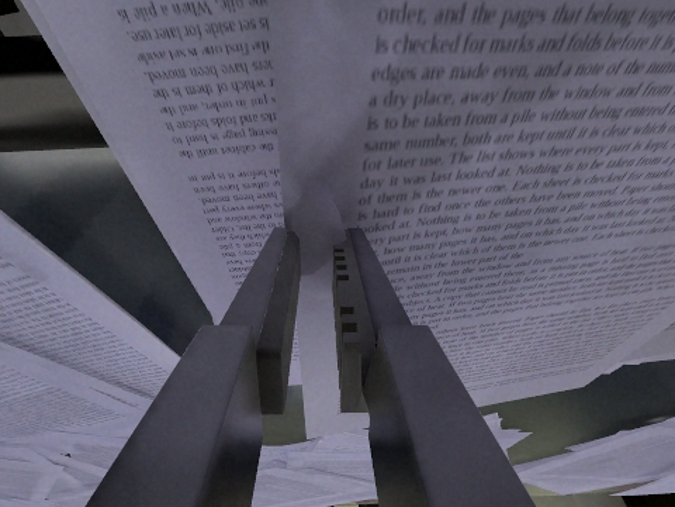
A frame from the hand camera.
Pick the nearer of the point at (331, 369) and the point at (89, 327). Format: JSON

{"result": "point at (331, 369)"}

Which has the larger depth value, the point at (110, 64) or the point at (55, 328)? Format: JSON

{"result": "point at (55, 328)"}

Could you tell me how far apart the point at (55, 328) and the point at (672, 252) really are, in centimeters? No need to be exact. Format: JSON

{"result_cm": 31}

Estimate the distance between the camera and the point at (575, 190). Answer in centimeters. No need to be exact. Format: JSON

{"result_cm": 10}

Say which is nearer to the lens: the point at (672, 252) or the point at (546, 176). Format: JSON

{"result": "point at (546, 176)"}

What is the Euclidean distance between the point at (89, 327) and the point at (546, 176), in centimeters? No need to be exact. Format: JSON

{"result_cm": 24}

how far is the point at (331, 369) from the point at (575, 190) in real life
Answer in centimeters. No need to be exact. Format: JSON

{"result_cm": 11}

